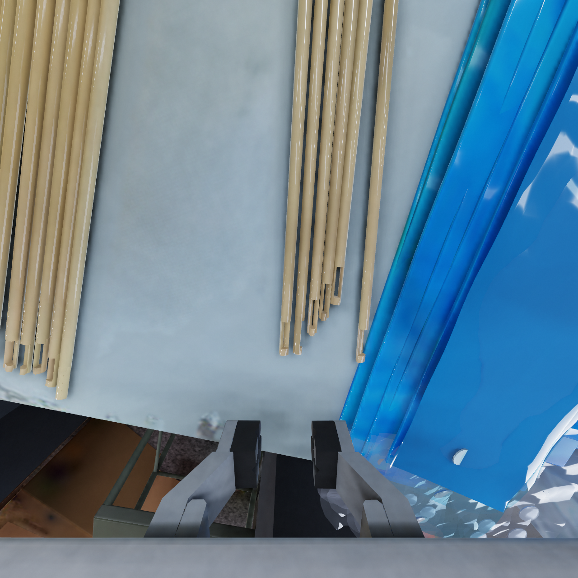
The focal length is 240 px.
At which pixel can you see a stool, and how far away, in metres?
[110,520], 0.394 metres

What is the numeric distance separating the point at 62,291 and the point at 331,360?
0.159 meters

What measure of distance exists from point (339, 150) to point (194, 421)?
0.609 ft

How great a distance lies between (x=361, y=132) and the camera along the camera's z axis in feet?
0.387

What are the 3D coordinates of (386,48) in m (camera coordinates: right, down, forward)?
(0.042, -0.105, 0.104)

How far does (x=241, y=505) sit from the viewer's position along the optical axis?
104.7 centimetres

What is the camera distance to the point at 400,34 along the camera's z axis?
10.8 cm

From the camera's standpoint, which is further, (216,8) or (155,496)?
(155,496)

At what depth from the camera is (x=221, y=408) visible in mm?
160

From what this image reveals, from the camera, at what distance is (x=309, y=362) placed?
0.151 meters

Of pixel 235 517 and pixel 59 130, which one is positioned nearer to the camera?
pixel 59 130

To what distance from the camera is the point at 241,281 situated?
0.137 meters

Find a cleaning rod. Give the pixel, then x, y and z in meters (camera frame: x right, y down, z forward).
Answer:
(54,249), at (-0.123, -0.021, 0.126)

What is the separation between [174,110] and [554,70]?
165 mm

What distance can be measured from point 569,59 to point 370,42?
78 millimetres

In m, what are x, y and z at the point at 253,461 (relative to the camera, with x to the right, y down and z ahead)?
(-0.013, 0.064, 0.089)

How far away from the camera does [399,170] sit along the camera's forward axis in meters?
0.122

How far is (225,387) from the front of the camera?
0.156 m

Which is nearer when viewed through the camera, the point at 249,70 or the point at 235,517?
the point at 249,70
